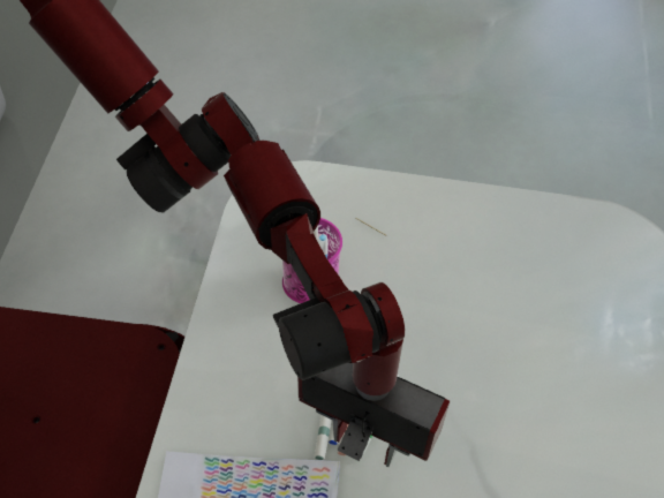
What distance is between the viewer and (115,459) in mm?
1159

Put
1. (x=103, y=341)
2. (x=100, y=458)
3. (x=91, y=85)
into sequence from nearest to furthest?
(x=91, y=85) < (x=100, y=458) < (x=103, y=341)

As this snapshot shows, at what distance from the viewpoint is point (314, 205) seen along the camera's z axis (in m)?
0.861

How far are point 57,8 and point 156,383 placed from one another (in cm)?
56.5

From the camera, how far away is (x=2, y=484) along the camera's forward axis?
1.134 m

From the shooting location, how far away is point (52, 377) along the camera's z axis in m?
1.230

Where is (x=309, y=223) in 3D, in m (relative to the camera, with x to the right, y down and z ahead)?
(-0.022, -0.026, 0.847)

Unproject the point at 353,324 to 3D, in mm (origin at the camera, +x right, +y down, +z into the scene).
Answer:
(19, 66, 752)

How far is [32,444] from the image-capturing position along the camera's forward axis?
1169 mm

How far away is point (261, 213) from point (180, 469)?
38.7 cm

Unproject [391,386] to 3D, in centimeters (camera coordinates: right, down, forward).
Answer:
(6.1, 14.1, 87.5)

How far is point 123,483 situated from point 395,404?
448 millimetres

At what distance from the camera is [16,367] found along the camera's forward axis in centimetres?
123.9

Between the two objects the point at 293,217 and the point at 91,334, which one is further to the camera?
the point at 91,334

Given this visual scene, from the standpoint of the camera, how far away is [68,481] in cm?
113.9

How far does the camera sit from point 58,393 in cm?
121.5

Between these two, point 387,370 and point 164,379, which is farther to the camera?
point 164,379

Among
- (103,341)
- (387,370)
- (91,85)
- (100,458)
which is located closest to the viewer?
(387,370)

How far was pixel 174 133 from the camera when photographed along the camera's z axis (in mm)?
940

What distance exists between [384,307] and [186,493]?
42.5 cm

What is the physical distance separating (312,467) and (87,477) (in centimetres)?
32.1

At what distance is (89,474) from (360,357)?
55.7 centimetres

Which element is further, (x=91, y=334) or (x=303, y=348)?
(x=91, y=334)
